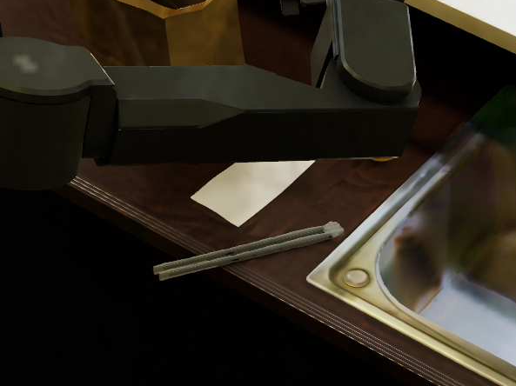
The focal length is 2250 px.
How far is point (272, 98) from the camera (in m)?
2.21
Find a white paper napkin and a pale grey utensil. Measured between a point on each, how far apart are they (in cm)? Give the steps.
White paper napkin: at (230, 198), depth ≈ 284.6 cm
Pale grey utensil: at (264, 246), depth ≈ 278.7 cm
Gap across the image ≈ 7.6 cm
Depth gap = 284.6 − 278.7 = 5.9 cm
Straight-line distance = √(gap across the image² + depth gap²) = √(7.6² + 5.9²) = 9.6 cm
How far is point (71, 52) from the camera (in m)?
2.14
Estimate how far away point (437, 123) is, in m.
2.96
